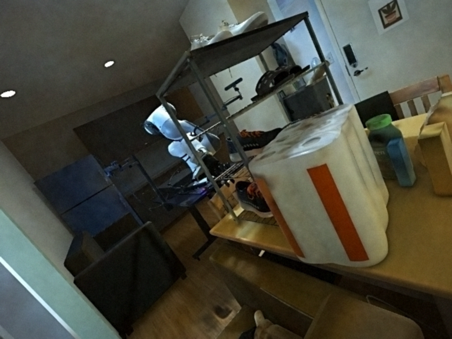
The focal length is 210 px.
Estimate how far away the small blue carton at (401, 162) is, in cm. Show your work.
True size ≈ 14.4 cm
Endpoints: (393, 138), (409, 185)
Apparent size = sqrt((409 - 393)^2 + (185 - 138)^2) = 50 px
Distance from the camera = focal length * true size / apparent size = 210 * 14.4 / 50 = 60.5 cm
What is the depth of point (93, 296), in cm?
168.2
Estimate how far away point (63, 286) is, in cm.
148.9
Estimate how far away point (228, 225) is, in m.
0.970
